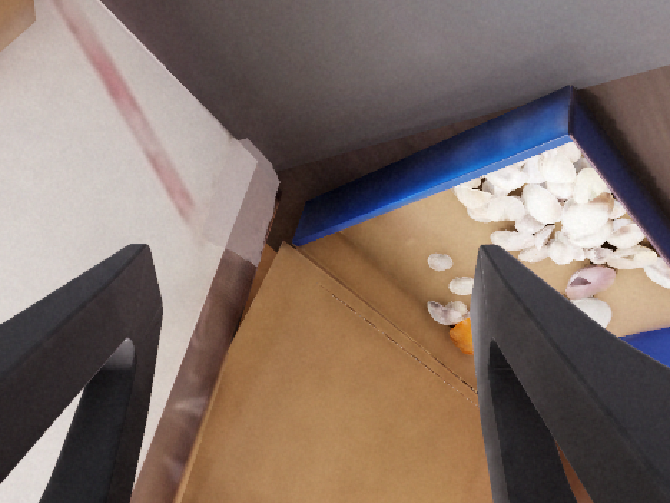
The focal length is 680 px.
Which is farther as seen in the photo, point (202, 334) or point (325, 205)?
point (325, 205)

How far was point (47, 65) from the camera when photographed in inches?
14.22

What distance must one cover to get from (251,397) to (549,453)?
36.4 centimetres

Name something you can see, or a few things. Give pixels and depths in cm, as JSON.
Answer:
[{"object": "pink seashell", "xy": [580, 290], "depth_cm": 50.9}]

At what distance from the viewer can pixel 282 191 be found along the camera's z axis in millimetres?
506

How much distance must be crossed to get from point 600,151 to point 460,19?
0.110 meters

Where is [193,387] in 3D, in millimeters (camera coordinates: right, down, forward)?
(-81, 78, 398)

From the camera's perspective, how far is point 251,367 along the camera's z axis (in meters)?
0.437

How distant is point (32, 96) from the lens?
0.350 metres

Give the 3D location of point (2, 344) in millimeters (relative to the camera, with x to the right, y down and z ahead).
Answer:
(-33, 9, 69)

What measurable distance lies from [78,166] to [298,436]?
22.6cm

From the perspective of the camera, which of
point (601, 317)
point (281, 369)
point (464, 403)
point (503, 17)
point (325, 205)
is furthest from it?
point (464, 403)

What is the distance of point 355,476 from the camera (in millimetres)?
497

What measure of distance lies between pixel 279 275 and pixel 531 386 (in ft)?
1.251

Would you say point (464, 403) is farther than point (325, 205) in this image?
Yes

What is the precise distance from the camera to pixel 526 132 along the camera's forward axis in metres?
0.382

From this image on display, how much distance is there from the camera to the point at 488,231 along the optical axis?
492 mm

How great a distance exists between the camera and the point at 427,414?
1.784 feet
